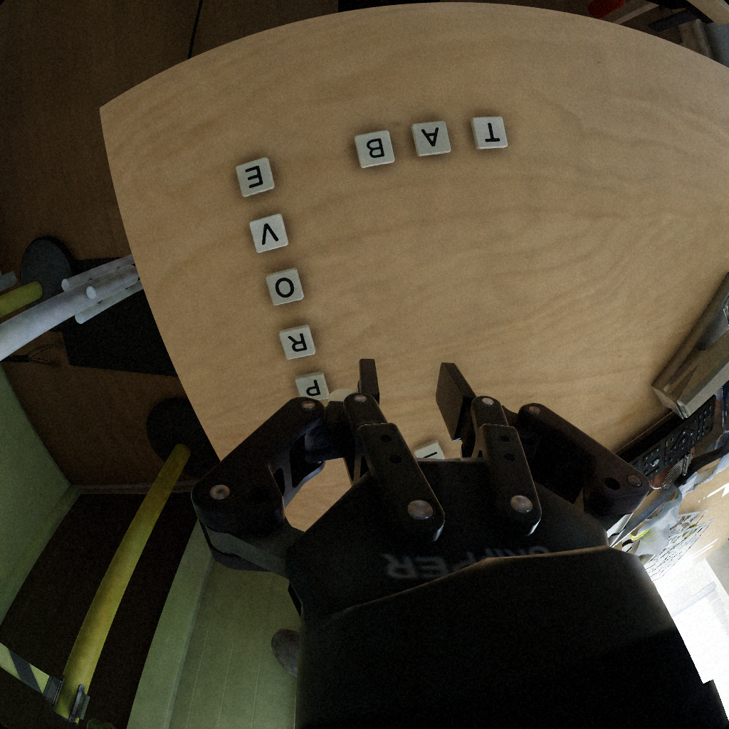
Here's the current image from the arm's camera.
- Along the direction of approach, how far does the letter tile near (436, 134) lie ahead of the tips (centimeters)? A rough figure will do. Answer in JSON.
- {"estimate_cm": 4}
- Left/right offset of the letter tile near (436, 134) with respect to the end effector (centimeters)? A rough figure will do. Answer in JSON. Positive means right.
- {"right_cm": 2}
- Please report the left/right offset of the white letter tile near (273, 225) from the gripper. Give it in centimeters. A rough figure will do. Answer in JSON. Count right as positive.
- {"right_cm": -7}
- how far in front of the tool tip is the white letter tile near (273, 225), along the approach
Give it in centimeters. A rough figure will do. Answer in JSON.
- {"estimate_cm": 4}
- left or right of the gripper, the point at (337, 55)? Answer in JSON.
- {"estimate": "left"}
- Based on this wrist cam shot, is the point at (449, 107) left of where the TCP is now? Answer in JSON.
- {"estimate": false}
